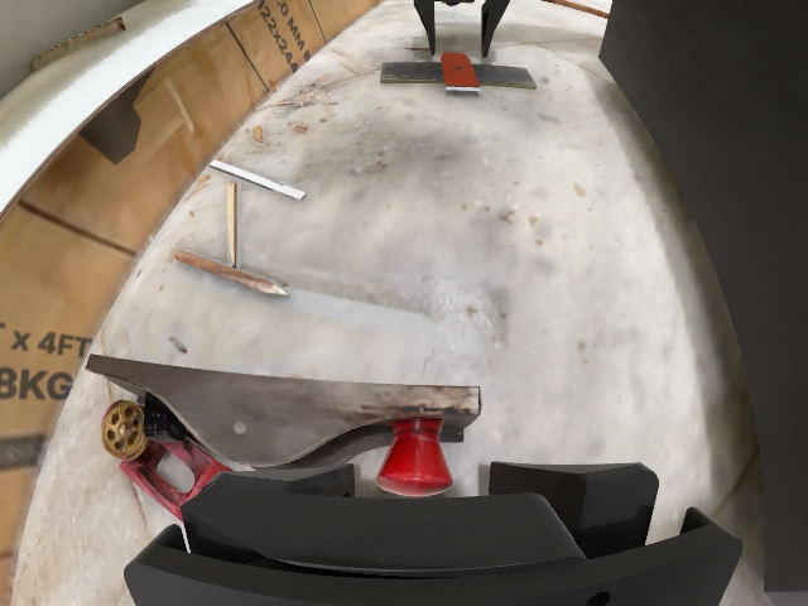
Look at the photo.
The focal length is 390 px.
| distance from fingertips to pixel (x=538, y=106) | 34.9 cm |
| distance from fingertips to pixel (x=292, y=82) | 41.1 cm |
| distance from fingertips to the wooden pencil | 17.6 cm |
| distance from fingertips to the thin wooden strip | 20.3 cm |
| distance from fingertips to pixel (x=710, y=360) | 19.2 cm |
| distance from fingertips to the orange plane iron at (x=461, y=67) | 39.9 cm |
| jaws-to-sharpening stone at (x=431, y=76) translation | 2.1 cm to the right / 30.2 cm up / 21.8 cm forward |
